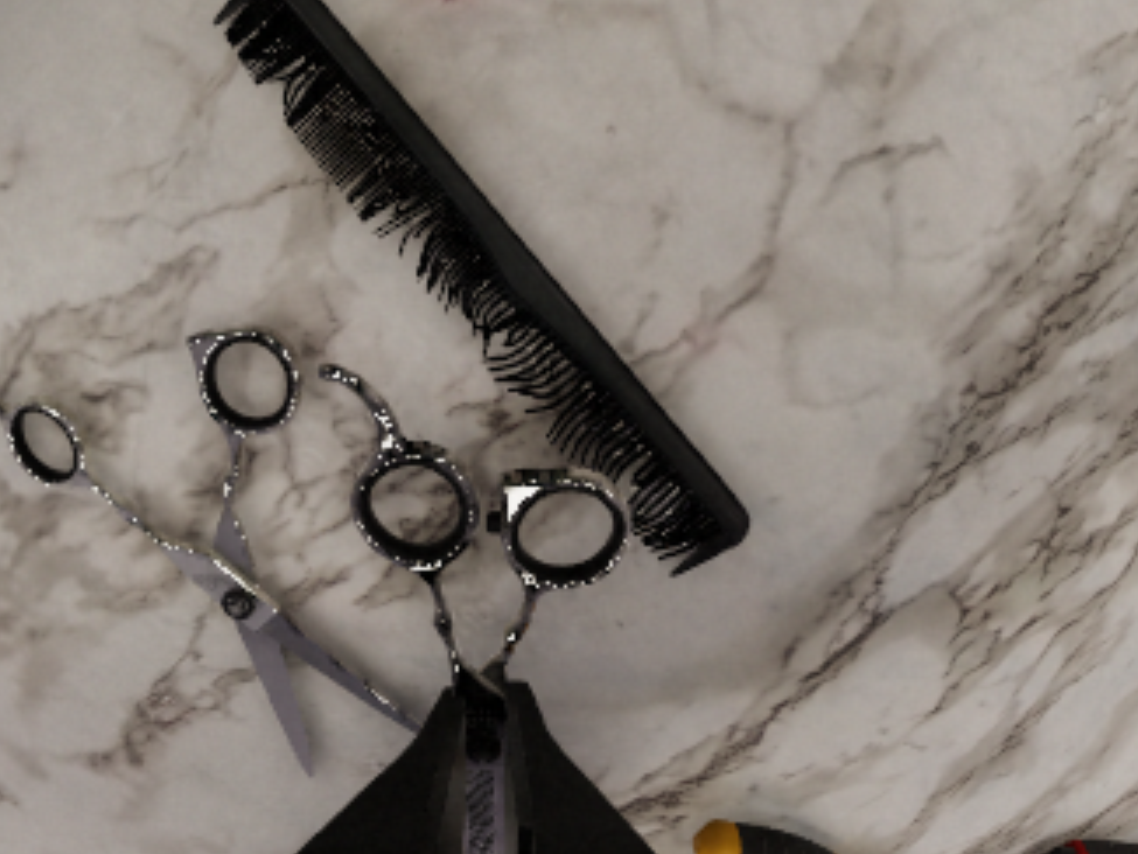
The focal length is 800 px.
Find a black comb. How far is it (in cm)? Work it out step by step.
Position in the image: (632, 404)
Opposite edges: (448, 297), (519, 238)
Apparent size = √((519 − 448)² + (297 − 238)²) = 92 px
True size ≈ 2.0 cm
Depth = focal length × true size / apparent size = 800 × 2.0 / 92 = 17.4 cm
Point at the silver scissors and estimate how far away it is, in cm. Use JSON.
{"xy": [484, 736], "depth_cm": 17.7}
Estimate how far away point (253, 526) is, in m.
0.203
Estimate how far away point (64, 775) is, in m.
0.253
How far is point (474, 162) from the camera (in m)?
0.165
